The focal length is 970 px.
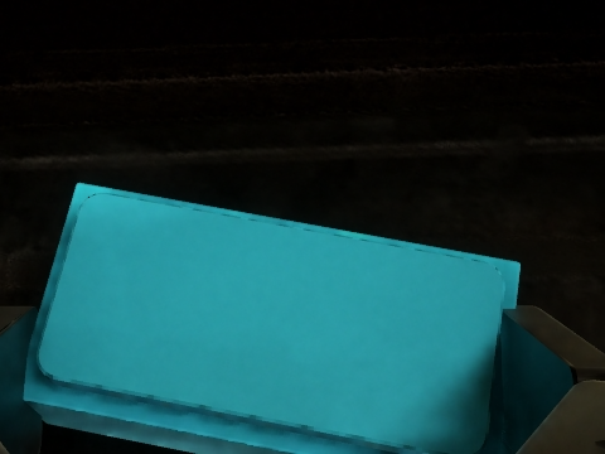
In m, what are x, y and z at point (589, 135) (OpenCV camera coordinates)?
(0.051, -0.016, 0.175)

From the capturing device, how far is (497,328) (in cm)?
12.8

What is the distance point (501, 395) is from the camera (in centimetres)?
12.9

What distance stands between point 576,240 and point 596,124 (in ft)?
0.075

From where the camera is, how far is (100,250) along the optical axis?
130mm

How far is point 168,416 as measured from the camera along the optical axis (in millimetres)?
127

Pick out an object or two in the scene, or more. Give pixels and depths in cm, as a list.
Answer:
- blue rectangular block (168,320): 12.7 cm

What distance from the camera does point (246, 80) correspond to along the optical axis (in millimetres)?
178

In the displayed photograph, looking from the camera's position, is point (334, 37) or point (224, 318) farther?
point (334, 37)

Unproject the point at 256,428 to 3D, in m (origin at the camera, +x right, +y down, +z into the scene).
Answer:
(-0.006, 0.026, 0.127)

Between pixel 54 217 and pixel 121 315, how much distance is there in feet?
0.153

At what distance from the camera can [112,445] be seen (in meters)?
0.153

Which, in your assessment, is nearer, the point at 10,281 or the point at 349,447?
the point at 349,447

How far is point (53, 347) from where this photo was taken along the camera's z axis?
125 millimetres

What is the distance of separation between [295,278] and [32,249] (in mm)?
58

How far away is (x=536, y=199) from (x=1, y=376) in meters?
0.096

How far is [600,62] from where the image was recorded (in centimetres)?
18.0
